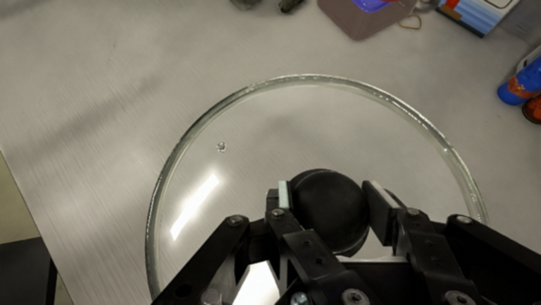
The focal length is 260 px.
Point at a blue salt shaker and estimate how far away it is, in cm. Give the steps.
Pixel: (527, 85)
Edge pixels: (517, 72), (534, 95)
Size in the image = √((534 - 517)² + (95 - 72)²) = 29 px
Physical size ≈ 4.1 cm
Distance = focal length × physical size / size in the image = 260 × 4.1 / 29 = 36.8 cm
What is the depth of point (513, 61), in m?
0.44
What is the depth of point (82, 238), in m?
0.34
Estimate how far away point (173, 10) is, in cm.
49.5
